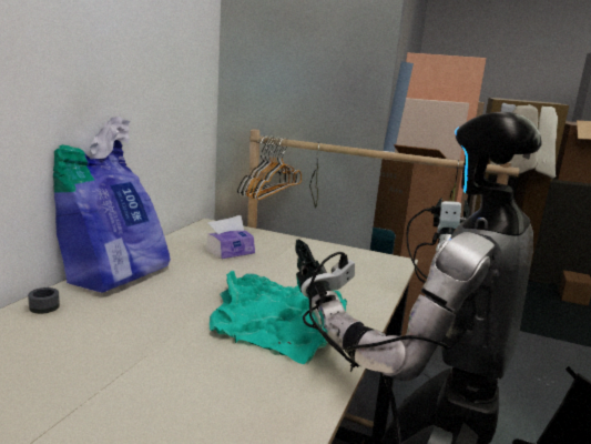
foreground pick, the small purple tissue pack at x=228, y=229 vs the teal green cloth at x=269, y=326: the teal green cloth
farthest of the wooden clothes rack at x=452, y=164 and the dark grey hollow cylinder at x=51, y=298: the wooden clothes rack
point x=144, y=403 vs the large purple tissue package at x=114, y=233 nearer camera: point x=144, y=403
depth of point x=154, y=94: 5.0 feet
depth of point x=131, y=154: 4.8 feet
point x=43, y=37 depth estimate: 3.7 feet
